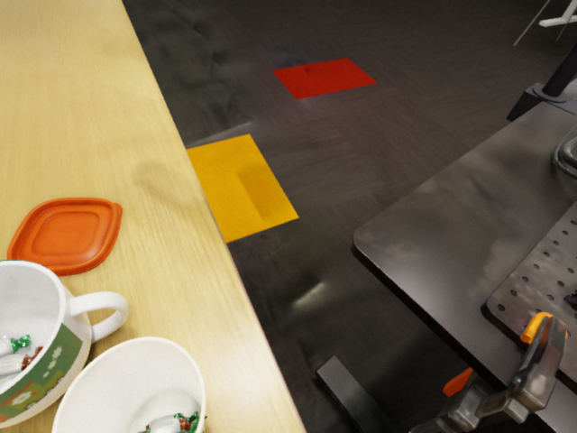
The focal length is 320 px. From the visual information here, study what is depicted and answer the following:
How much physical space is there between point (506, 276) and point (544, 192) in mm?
174

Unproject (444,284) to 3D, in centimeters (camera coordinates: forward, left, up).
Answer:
(33.6, -16.3, -7.1)

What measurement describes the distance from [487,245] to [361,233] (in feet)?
0.477

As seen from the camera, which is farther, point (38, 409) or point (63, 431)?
point (38, 409)

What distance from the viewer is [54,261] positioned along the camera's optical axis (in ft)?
1.214

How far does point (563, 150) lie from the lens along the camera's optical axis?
478mm

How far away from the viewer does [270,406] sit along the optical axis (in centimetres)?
30.1

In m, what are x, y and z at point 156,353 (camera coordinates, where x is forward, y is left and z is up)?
(0.241, 0.099, -0.102)

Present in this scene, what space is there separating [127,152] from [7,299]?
272mm

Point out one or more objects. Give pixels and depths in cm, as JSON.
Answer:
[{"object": "wrapped mint", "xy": [9, 347], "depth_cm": 29.8}, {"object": "red lid", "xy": [92, 230], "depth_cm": 40.3}]

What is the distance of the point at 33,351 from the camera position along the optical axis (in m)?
0.308

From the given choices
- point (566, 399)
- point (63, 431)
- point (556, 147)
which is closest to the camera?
point (63, 431)

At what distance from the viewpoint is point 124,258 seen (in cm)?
38.8

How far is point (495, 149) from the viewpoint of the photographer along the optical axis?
1.625ft

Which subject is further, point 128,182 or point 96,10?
point 96,10

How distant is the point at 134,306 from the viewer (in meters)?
0.352

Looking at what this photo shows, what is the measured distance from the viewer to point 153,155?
0.508 metres

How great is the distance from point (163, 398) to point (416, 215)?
334mm
